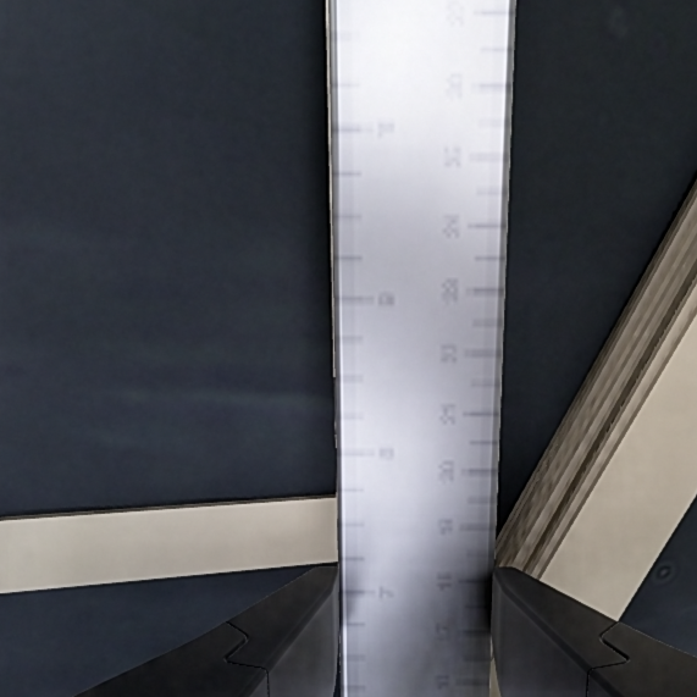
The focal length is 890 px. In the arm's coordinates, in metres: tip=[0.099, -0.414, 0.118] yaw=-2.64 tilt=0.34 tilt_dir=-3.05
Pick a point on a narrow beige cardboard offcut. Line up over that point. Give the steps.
Narrow beige cardboard offcut: pixel (204, 525)
Where the gripper would land: (360, 467)
Offset right in the picture ≈ -0.033 m
Offset up in the picture ≈ -0.006 m
Picture right, in the arm's axes = (cos(yaw), sin(yaw)) = (cos(-2.64), sin(-2.64)) = (-0.877, -0.481)
Picture up, in the arm's axes = (-sin(yaw), cos(yaw)) = (0.481, -0.877)
Move = offset right × picture right + offset up × picture up = -0.033 × (-0.877, -0.481) + (-0.006) × (0.481, -0.877) = (0.026, 0.021) m
Target = tip + move = (0.099, -0.414) + (0.026, 0.021) = (0.125, -0.393) m
Distance to move = √(0.026² + 0.021²) = 0.033 m
Already lined up (within 0.02 m)? 0.033 ≥ 0.02, so no
